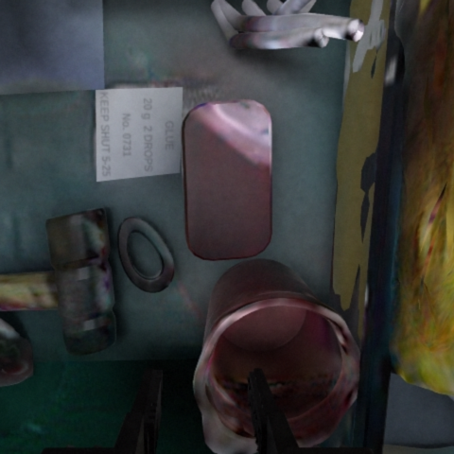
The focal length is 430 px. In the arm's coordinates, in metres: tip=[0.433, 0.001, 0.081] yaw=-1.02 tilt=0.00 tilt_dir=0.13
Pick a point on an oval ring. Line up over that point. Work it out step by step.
Oval ring: at (159, 280)
Going straight down, the gripper lands at: (203, 380)
Error right in the picture ≈ -0.024 m
Error up in the picture ≈ 0.028 m
Picture right, in the arm's axes = (cos(yaw), sin(yaw)) = (cos(-1.02), sin(-1.02)) = (0.523, -0.852)
Picture up, in the arm's axes = (-sin(yaw), cos(yaw)) = (0.852, 0.523)
Move = error right × picture right + error up × picture up = -0.024 × (0.523, -0.852) + 0.028 × (0.852, 0.523) = (0.011, 0.035) m
Target = tip + move = (0.433, 0.001) + (0.011, 0.035) = (0.444, 0.036) m
Distance to move = √(0.011² + 0.035²) = 0.037 m
Already lined up (within 0.02 m)? 0.037 ≥ 0.02, so no
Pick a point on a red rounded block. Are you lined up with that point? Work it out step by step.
Red rounded block: at (219, 164)
Going straight down, the gripper lands at: (203, 380)
Error right in the picture ≈ 0.009 m
Error up in the picture ≈ 0.094 m
Picture right, in the arm's axes = (cos(yaw), sin(yaw)) = (cos(-1.02), sin(-1.02)) = (0.523, -0.852)
Picture up, in the arm's axes = (-sin(yaw), cos(yaw)) = (0.852, 0.523)
Move = error right × picture right + error up × picture up = 0.009 × (0.523, -0.852) + 0.094 × (0.852, 0.523) = (0.085, 0.041) m
Target = tip + move = (0.433, 0.001) + (0.085, 0.041) = (0.518, 0.042) m
Distance to move = √(0.085² + 0.041²) = 0.094 m
Lined up (within 0.02 m)? 0.094 ≥ 0.02, so no
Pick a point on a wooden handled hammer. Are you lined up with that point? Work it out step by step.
Wooden handled hammer: at (78, 255)
Going straight down, the gripper lands at: (203, 380)
Error right in the picture ≈ -0.066 m
Error up in the picture ≈ 0.046 m
Picture right, in the arm's axes = (cos(yaw), sin(yaw)) = (cos(-1.02), sin(-1.02)) = (0.523, -0.852)
Picture up, in the arm's axes = (-sin(yaw), cos(yaw)) = (0.852, 0.523)
Move = error right × picture right + error up × picture up = -0.066 × (0.523, -0.852) + 0.046 × (0.852, 0.523) = (0.005, 0.080) m
Target = tip + move = (0.433, 0.001) + (0.005, 0.080) = (0.438, 0.081) m
Distance to move = √(0.005² + 0.080²) = 0.080 m
Lined up (within 0.02 m)? 0.080 ≥ 0.02, so no
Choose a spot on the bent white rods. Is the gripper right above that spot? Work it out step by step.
Bent white rods: at (307, 32)
Going straight down, the gripper lands at: (203, 380)
Error right in the picture ≈ 0.041 m
Error up in the picture ≈ 0.147 m
Picture right, in the arm's axes = (cos(yaw), sin(yaw)) = (cos(-1.02), sin(-1.02)) = (0.523, -0.852)
Picture up, in the arm's axes = (-sin(yaw), cos(yaw)) = (0.852, 0.523)
Move = error right × picture right + error up × picture up = 0.041 × (0.523, -0.852) + 0.147 × (0.852, 0.523) = (0.147, 0.042) m
Target = tip + move = (0.433, 0.001) + (0.147, 0.042) = (0.580, 0.043) m
Distance to move = √(0.147² + 0.042²) = 0.153 m
Lined up (within 0.02 m)? 0.153 ≥ 0.02, so no
